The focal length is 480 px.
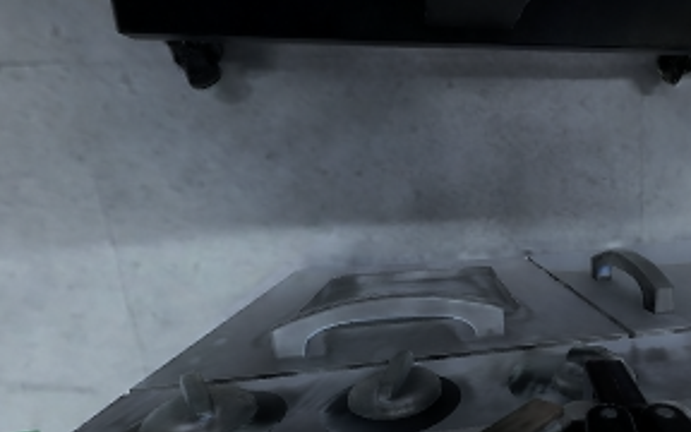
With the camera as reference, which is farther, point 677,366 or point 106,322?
point 106,322

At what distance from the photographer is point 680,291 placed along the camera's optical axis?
278mm

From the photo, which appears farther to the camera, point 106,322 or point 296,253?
point 106,322

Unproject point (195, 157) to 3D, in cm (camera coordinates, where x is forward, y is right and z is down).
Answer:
(60.7, -13.5, -5.3)

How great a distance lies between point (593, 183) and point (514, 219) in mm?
106

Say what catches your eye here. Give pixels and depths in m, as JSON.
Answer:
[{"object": "toy oven knob", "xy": [373, 392], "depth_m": 0.190}, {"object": "toy oven door", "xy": [284, 332], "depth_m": 0.268}]

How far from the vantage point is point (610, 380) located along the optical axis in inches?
4.80

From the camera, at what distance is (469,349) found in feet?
0.78

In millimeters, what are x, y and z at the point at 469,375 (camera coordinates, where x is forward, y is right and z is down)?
(206, 56, 73)

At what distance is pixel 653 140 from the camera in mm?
509

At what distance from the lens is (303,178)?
1.932 feet

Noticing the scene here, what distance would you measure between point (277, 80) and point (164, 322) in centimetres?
29.7

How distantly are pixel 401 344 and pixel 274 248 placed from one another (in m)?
0.35

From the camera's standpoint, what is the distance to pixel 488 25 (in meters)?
0.45

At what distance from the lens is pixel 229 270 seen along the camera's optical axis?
0.61m

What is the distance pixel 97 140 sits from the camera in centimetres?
62.3

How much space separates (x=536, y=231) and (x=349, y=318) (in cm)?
36.3
